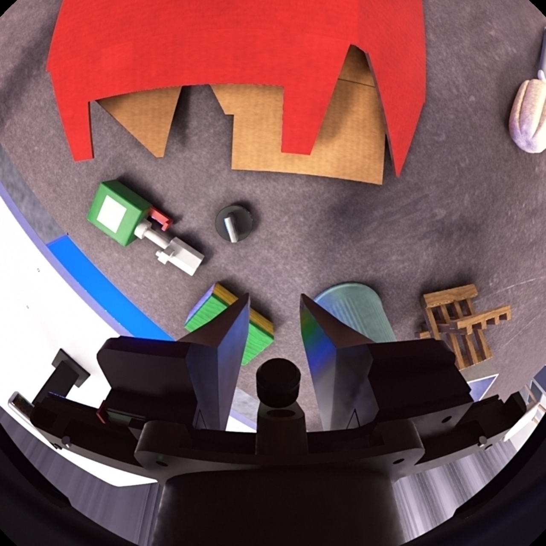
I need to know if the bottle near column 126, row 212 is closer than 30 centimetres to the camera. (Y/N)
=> Y
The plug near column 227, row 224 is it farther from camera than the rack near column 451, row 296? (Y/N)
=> N
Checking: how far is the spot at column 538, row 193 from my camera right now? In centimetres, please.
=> 19.9 centimetres
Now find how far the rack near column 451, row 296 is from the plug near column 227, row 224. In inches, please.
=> 9.5 inches
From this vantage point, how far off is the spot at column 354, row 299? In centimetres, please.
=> 21.8 centimetres
